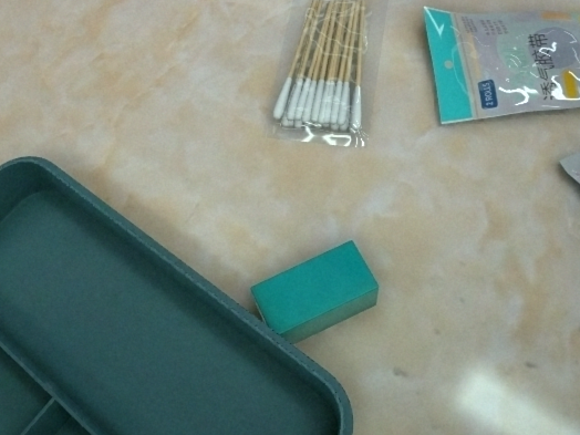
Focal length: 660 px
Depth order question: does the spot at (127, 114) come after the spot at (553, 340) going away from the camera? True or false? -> True.
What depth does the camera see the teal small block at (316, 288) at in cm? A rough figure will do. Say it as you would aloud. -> Twenty-nine centimetres.
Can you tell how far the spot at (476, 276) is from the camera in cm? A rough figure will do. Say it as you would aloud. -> Thirty-two centimetres.
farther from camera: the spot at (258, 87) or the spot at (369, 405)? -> The spot at (258, 87).
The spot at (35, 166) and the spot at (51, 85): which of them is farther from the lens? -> The spot at (51, 85).
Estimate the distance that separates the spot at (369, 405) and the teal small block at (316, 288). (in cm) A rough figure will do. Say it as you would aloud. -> Six centimetres.
